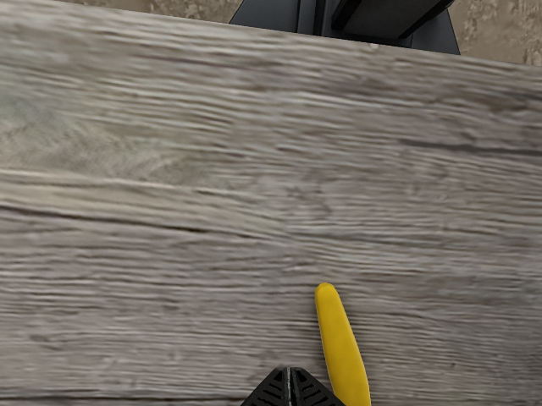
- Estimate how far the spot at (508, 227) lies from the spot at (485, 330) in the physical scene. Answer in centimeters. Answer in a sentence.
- The direct distance between the spot at (485, 330) and the spot at (508, 227) works out to 6 centimetres.
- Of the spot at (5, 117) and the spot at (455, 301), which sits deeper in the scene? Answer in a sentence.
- Of the spot at (5, 117) and the spot at (455, 301), the camera is farther from the spot at (455, 301).
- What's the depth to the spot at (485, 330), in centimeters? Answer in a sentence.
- The distance between the lens and the spot at (485, 330) is 14 centimetres.
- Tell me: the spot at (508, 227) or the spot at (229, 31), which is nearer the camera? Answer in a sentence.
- Out of the spot at (508, 227) and the spot at (229, 31), closest to the camera is the spot at (229, 31).
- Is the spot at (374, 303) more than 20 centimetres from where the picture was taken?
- no
